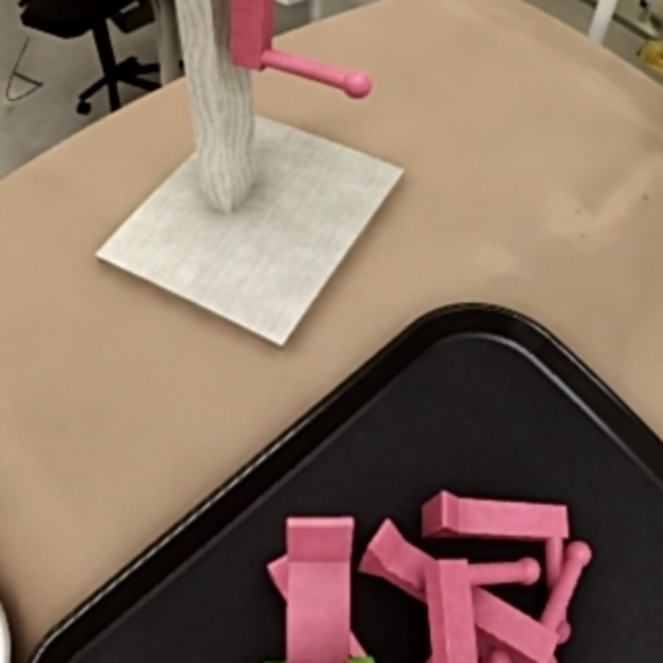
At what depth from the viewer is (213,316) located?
11.90 inches

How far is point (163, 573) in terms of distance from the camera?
0.23 metres

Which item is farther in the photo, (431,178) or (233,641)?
(431,178)

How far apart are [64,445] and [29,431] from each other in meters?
0.02

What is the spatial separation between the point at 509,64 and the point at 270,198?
0.996 feet

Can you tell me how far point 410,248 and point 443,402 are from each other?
10.5 cm

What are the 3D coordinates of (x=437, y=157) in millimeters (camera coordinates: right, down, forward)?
(77, -127, 392)

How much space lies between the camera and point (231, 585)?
0.747 feet

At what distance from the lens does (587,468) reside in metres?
0.27

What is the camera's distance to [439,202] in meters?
0.37

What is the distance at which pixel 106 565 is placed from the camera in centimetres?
23.0

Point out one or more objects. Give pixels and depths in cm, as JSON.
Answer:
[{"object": "stand", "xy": [217, 225], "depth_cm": 33.0}, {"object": "pink rod", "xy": [447, 635], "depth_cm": 18.7}]

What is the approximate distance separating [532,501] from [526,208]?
20.7 cm

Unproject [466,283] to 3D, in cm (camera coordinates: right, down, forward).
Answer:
(8.1, -3.0, 33.2)

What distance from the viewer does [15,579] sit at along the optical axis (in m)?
0.22

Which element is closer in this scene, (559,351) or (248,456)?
(248,456)

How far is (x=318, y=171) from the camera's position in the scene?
36.1cm
